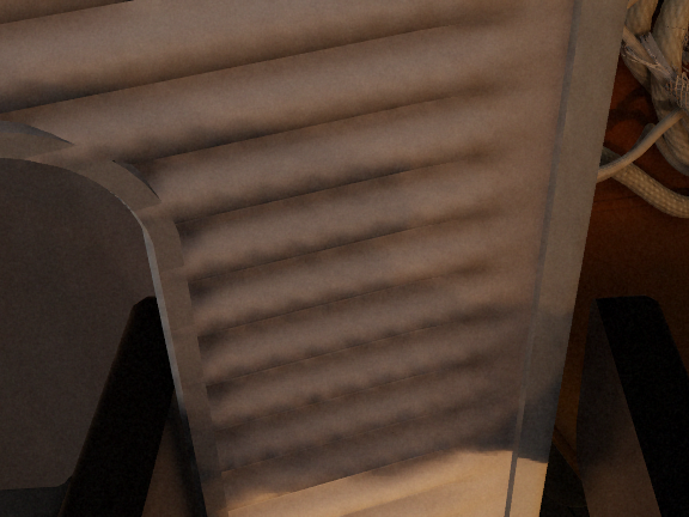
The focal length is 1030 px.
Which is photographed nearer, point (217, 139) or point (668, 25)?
point (217, 139)

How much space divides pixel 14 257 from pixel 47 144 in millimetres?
293

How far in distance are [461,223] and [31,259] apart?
0.931 ft

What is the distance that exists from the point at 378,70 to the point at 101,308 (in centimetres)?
27.0

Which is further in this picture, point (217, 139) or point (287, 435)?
point (287, 435)

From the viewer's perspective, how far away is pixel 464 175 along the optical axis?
85 mm

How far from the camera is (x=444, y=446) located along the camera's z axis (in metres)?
0.106

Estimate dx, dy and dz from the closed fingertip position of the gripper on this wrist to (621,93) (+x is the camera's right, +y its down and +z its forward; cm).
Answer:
(16.3, -11.2, 50.8)

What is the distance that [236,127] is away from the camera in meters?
0.074

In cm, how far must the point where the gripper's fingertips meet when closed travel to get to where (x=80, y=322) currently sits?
23.0

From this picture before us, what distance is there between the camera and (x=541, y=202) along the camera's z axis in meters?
0.089

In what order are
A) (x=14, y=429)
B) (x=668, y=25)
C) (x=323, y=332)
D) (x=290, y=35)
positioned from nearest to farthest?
1. (x=290, y=35)
2. (x=323, y=332)
3. (x=14, y=429)
4. (x=668, y=25)

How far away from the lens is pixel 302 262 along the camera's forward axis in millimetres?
86

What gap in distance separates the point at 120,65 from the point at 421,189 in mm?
27

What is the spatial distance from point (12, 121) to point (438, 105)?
1.23 inches

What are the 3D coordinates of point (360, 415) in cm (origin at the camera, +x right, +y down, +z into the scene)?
(0.2, 1.5, 10.0)

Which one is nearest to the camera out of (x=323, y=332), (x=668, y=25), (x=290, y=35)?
(x=290, y=35)

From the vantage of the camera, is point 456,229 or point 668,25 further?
point 668,25

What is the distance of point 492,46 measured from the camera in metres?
0.077

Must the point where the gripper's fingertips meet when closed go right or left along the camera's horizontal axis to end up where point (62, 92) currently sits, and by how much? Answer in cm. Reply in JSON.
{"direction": "left", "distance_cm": 2.5}

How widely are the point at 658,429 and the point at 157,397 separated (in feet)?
0.145

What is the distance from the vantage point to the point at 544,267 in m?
0.093

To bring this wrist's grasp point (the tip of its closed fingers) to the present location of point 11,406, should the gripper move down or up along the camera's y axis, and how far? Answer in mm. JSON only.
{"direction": "down", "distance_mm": 32}

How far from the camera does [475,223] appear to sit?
89 mm

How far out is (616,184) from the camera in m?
0.629

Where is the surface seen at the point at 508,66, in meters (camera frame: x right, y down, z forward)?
(0.013, -0.015, 0.078)

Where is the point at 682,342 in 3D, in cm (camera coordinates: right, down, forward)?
(18.8, 4.7, 56.4)
